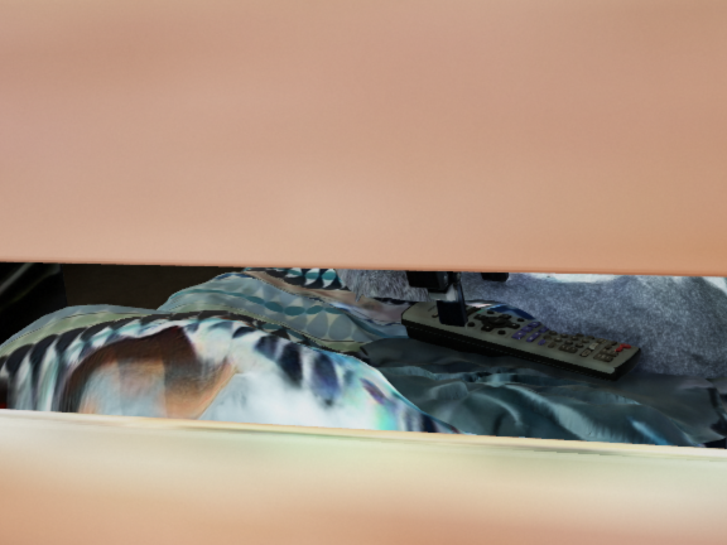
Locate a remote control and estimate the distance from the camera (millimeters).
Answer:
(606, 366), 928 millimeters

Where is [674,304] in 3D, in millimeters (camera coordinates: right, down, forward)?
(240, 25, 963)

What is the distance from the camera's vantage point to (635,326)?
0.970 metres

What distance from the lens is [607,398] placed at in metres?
0.848

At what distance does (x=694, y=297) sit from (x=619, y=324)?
2.41 inches

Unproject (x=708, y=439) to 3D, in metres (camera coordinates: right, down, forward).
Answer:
(0.235, 0.114, 0.852)

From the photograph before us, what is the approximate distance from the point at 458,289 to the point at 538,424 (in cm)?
12.9

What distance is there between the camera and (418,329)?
1.021 meters

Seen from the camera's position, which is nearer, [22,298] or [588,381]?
[588,381]

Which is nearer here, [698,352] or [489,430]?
[489,430]

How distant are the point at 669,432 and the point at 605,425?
0.042 metres

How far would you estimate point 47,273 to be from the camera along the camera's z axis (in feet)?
4.502

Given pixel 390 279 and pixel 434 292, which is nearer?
pixel 434 292

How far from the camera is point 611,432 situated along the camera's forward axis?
0.814 meters

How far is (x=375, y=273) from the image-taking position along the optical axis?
3.477ft

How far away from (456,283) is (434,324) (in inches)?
4.09

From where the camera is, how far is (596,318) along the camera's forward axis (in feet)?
3.210

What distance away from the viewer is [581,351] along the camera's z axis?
37.39 inches
